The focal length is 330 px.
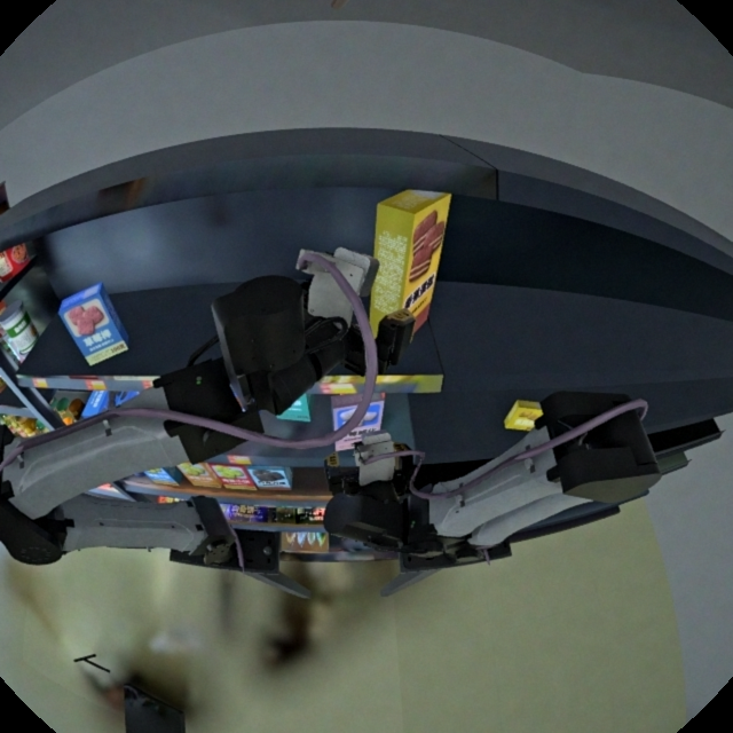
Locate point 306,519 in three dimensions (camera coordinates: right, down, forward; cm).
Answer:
(-20.7, 52.8, 104.6)

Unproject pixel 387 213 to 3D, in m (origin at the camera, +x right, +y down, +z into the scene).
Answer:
(0.025, -0.180, 0.360)

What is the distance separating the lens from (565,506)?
0.972ft

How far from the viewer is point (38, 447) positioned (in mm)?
174

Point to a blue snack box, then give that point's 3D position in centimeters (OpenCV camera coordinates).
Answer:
(107, 332), at (-44.1, -5.7, 44.0)

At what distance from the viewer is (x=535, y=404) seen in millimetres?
658

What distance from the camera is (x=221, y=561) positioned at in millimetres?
453

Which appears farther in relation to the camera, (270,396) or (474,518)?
(474,518)

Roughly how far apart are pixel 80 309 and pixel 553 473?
65.6 centimetres

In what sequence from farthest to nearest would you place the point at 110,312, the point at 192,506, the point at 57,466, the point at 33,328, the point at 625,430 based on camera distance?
the point at 33,328 → the point at 110,312 → the point at 192,506 → the point at 625,430 → the point at 57,466

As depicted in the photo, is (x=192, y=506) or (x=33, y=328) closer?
(x=192, y=506)

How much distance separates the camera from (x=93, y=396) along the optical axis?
1.892 ft

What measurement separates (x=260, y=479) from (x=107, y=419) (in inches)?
25.79

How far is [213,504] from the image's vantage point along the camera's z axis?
0.42 metres

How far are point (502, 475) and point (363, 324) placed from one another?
0.20 m

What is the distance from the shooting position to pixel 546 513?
312mm

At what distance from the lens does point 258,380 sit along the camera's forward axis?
0.914 ft

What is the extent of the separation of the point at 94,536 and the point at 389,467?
410mm
